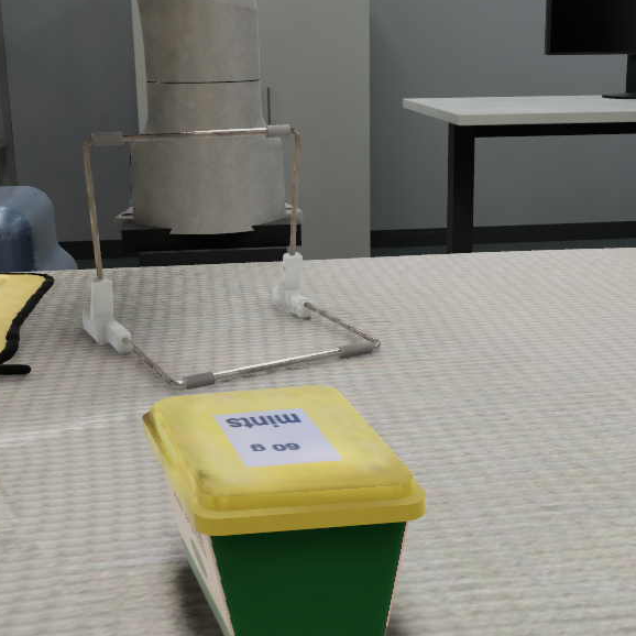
Query: Depth to the point at x=602, y=552, please. I need it in millimeters. Answer in JSON.
Result: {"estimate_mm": 412}
Query: Find the distance between the wire rack near x=291, y=296 and the camera. I need it in millimeters. Answer in JSON.
Result: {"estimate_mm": 770}
Query: What's the distance to the point at x=179, y=184 from the camera position in millimeters? Answer in JSON.
Result: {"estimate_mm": 1011}
Query: Do you think the point at x=419, y=321 or the point at x=409, y=271 is closer to the camera? Answer in JSON.
Result: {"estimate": "point at x=419, y=321"}
Query: Ranking the point at x=182, y=13 and the point at x=506, y=491 by distance from the camera, which comes out farther? Answer in JSON.
Result: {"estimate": "point at x=182, y=13"}
Query: What is the distance between the camera and the point at x=219, y=225 in millimeters? Answer in JSON.
Result: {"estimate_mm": 1011}
Query: What's the spatial distance between the point at x=602, y=552 and the point at x=182, y=13 in millimeters? Answer in JSON.
Result: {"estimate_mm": 713}
Query: What is the Euclidean distance between the point at x=409, y=271 and the wire rack near x=291, y=296 in millimeters? Answer in JSON.
Result: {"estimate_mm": 171}
